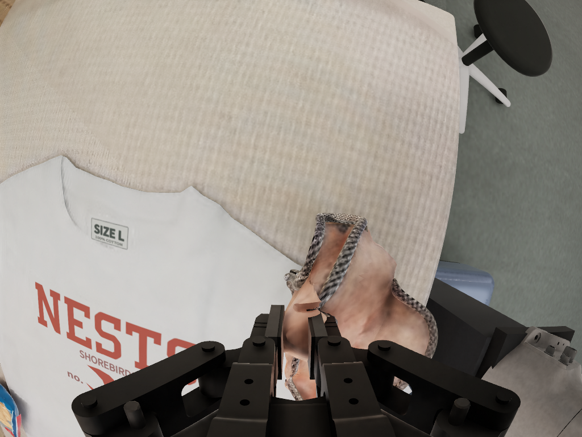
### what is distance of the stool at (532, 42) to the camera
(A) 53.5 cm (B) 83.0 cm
A

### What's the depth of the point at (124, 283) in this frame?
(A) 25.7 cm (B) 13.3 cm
A

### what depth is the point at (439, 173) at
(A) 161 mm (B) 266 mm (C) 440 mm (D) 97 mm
B

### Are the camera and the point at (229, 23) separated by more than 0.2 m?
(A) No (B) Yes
B

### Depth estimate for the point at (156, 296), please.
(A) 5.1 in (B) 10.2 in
B

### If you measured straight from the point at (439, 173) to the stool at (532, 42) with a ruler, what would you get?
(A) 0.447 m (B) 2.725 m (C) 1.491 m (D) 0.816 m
D

